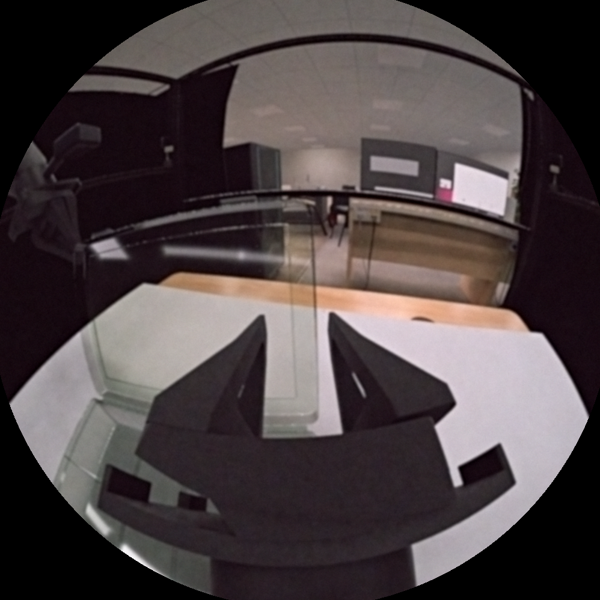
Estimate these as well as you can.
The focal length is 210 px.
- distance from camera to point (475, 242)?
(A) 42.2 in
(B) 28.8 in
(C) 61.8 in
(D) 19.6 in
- A
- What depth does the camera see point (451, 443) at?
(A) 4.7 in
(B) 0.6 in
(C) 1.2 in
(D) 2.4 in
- A
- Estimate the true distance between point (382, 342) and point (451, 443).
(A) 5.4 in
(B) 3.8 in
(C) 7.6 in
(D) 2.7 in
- A
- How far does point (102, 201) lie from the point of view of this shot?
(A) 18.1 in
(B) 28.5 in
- B
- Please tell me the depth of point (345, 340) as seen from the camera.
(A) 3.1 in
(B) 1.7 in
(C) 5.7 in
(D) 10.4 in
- A
